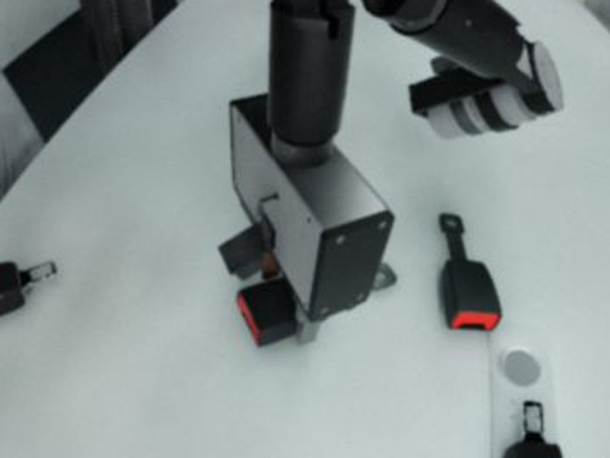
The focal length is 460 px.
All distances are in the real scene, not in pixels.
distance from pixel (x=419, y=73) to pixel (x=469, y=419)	60 cm
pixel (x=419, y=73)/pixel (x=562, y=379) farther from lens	Pixel (x=419, y=73)
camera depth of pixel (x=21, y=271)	40 cm
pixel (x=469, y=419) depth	36 cm
